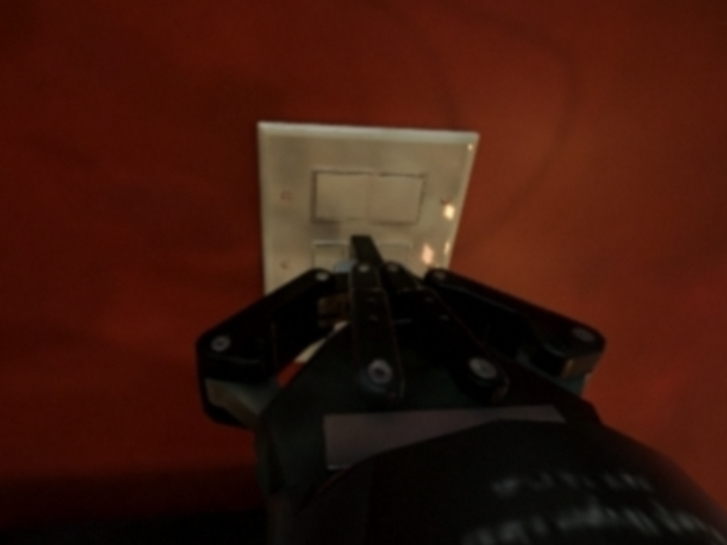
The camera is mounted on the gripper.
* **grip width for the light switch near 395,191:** 2.7 centimetres
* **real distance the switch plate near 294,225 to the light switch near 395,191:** 6.3 centimetres
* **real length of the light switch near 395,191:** 5.9 centimetres
